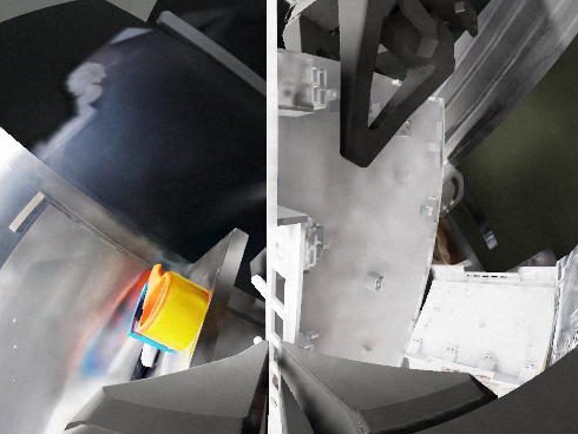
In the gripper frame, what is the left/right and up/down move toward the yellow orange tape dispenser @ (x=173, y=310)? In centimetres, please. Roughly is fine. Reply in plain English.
Aligning the claw with the yellow orange tape dispenser @ (x=173, y=310) in gripper coordinates takes 10 cm left and 5 cm down.
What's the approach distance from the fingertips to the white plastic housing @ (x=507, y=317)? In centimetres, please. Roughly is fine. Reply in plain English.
The forward offset of the white plastic housing @ (x=507, y=317) from the gripper's fingertips along the gripper's pointing direction is 15 cm.
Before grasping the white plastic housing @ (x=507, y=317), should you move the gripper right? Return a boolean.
true
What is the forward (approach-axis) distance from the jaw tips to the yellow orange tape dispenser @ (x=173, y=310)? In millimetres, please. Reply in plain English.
Ignoring sideways offset, the yellow orange tape dispenser @ (x=173, y=310) is ahead of the fingertips along the gripper's pointing direction by 171 mm.
